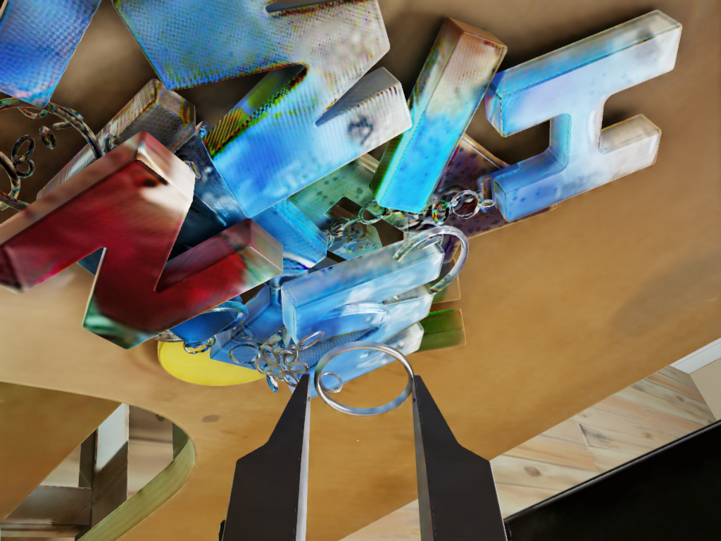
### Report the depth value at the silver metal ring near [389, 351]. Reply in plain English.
It's 14.5 cm away.

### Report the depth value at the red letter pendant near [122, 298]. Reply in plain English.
It's 13.5 cm away.

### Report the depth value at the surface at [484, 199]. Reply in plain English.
It's 16.1 cm away.

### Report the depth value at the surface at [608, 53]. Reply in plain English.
It's 12.8 cm away.

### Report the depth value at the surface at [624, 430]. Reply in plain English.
It's 166.8 cm away.

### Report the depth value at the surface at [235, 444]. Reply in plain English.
It's 26.9 cm away.

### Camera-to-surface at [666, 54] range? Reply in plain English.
About 13.3 cm from the camera.

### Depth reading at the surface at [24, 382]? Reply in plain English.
It's 19.8 cm away.

